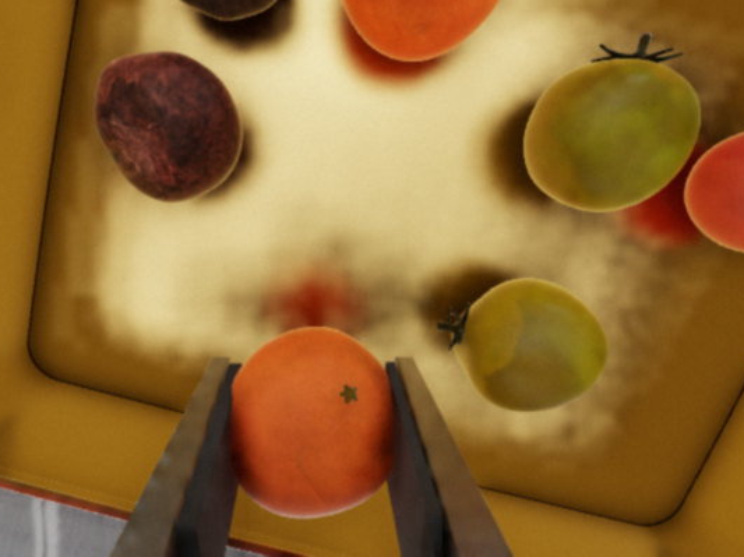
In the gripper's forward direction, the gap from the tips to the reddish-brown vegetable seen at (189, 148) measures 2.1 centimeters.
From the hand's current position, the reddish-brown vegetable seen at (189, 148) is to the left.
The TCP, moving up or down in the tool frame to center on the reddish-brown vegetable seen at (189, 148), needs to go 5.7 centimeters up.
